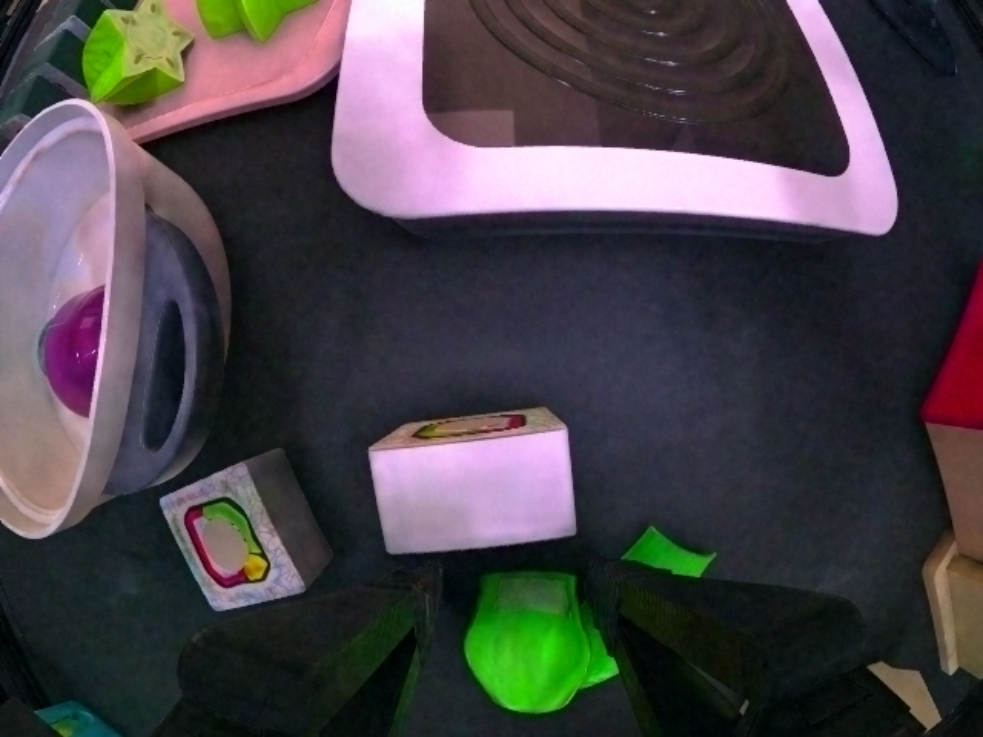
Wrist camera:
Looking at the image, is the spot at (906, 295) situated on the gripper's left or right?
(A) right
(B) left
(A)
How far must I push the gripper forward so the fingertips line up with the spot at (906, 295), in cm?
0.8 cm.
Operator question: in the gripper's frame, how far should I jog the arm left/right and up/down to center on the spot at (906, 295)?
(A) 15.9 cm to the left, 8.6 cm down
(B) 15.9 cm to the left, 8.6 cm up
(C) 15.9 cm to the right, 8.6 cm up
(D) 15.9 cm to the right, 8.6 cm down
(C)
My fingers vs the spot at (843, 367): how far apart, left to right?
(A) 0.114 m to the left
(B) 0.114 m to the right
(B)
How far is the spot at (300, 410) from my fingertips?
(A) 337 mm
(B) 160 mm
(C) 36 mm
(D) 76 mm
(D)
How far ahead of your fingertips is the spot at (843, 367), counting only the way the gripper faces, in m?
0.006 m.
